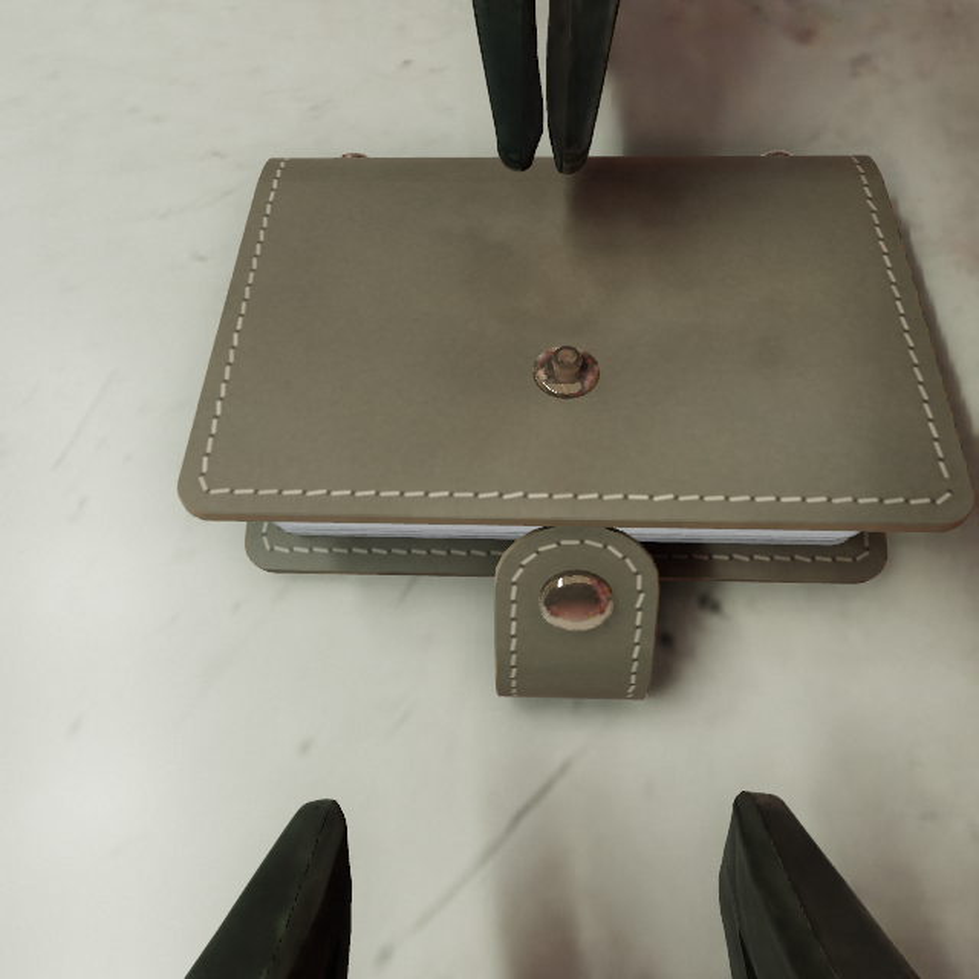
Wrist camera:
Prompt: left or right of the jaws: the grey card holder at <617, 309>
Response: right

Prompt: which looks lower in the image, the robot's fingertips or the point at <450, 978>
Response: the point at <450, 978>

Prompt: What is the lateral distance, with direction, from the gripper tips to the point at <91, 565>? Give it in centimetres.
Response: 7.3 to the left

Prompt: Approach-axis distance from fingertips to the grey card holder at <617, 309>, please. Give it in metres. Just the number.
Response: 0.065

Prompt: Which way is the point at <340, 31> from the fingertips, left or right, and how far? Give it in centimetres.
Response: 3.6 to the left

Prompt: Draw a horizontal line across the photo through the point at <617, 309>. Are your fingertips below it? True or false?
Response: true

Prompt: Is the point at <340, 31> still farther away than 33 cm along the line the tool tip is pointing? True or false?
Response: false

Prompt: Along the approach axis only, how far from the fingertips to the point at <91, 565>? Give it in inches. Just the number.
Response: 2.3

